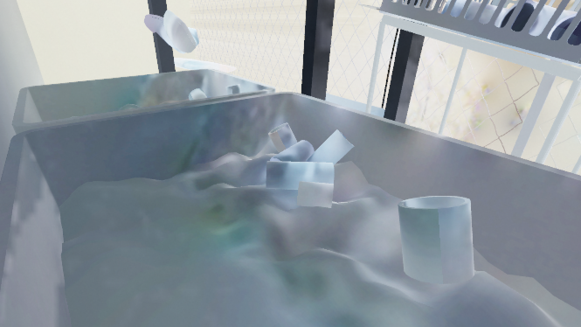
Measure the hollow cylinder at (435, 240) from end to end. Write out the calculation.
Real span ≈ 8.0 cm
Endpoints: (433, 196), (438, 283)
Span in pixels = √((438 − 433)² + (283 − 196)²) = 87 px
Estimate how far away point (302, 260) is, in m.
0.30
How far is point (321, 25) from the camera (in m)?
0.65
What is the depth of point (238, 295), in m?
0.25
